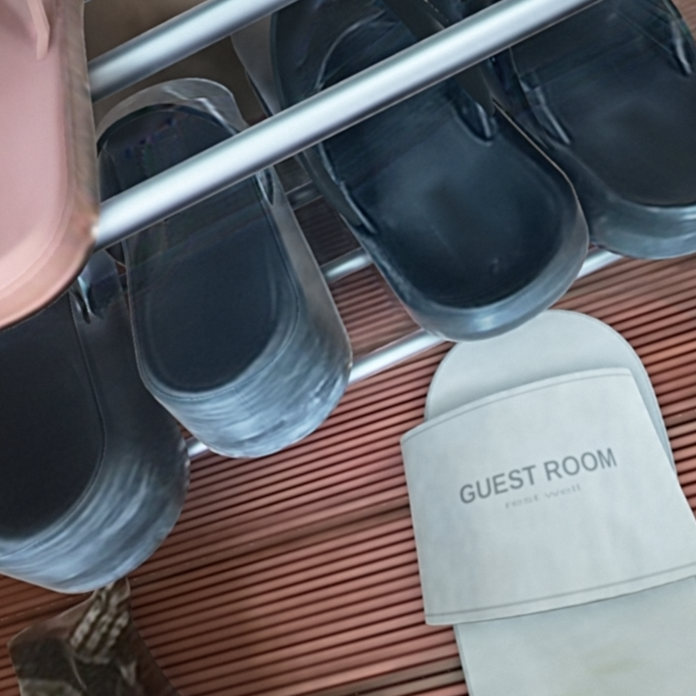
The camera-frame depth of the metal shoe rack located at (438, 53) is 14 cm.
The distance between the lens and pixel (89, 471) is 21 cm.
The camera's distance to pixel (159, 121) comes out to 33 cm.
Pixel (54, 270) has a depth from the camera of 12 cm.
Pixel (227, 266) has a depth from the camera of 25 cm.
